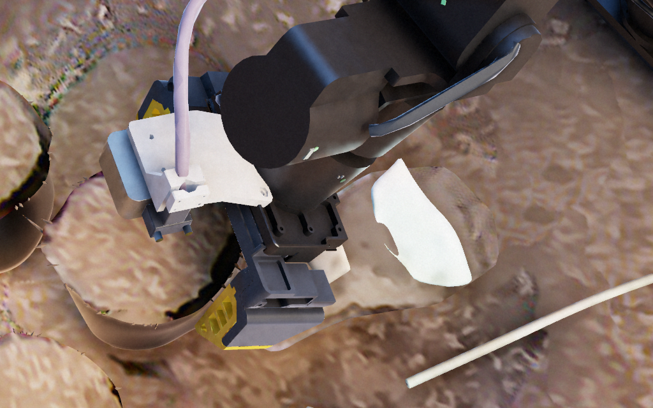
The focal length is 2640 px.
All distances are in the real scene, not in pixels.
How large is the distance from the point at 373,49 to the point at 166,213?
5.61 inches

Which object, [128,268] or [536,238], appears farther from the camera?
[536,238]

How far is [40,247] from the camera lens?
1452mm

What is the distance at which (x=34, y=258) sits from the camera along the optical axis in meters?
1.568

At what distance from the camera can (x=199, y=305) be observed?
1445 millimetres

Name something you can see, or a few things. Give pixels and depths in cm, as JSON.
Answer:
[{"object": "white scrap", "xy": [428, 238], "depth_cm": 155.1}, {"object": "thin white stick", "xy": [541, 324], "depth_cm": 154.1}]

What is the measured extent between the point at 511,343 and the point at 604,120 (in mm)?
152

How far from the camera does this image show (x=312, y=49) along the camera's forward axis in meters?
1.284

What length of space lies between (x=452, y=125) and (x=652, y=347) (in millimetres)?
181

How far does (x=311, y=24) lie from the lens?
1.297m

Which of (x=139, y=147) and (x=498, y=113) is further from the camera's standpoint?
(x=498, y=113)

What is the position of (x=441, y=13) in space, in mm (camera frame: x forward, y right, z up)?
(1314, 57, 95)

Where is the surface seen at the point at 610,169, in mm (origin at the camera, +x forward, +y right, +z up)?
(1579, 170, 21)

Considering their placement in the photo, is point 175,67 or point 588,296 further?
point 588,296

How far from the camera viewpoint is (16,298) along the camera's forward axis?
61.35 inches

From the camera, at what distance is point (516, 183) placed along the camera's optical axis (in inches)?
62.04

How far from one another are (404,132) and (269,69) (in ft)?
0.338

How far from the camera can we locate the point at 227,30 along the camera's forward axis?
64.04 inches
